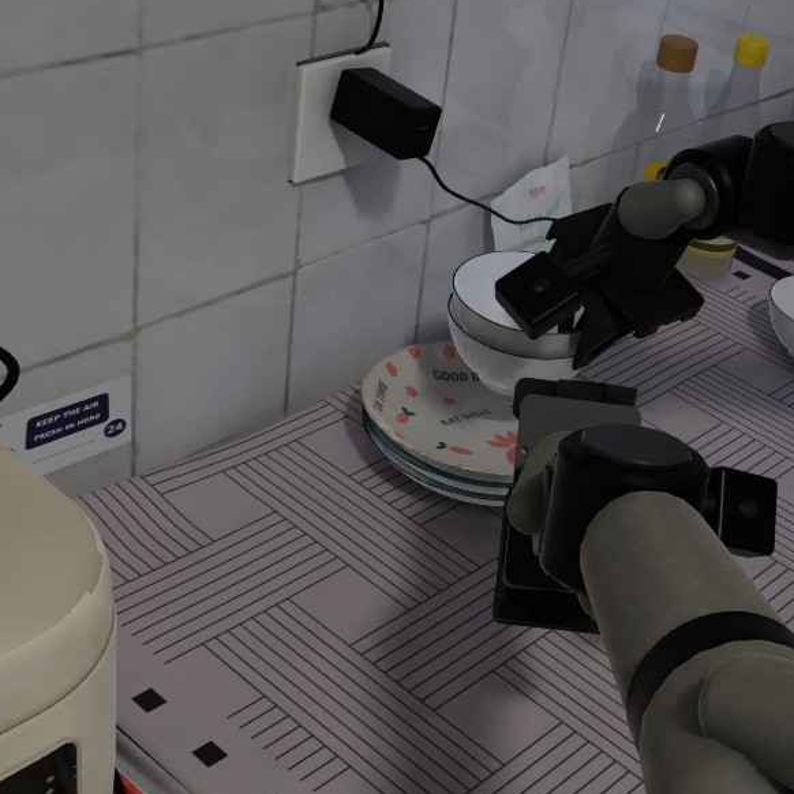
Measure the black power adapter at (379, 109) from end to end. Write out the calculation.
Actual span ≈ 7.7 cm
Opposite edges: (337, 85), (432, 140)
Apparent span = sqrt((432 - 337)^2 + (140 - 85)^2) = 110 px
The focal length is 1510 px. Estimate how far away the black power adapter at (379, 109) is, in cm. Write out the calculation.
Depth = focal length * actual span / apparent span = 1510 * 7.7 / 110 = 105.7 cm
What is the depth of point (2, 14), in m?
0.84
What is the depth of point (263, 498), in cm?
108.7
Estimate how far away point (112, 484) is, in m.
1.06
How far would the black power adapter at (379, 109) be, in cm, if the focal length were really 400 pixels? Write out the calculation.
Depth = focal length * actual span / apparent span = 400 * 7.7 / 110 = 28.0 cm
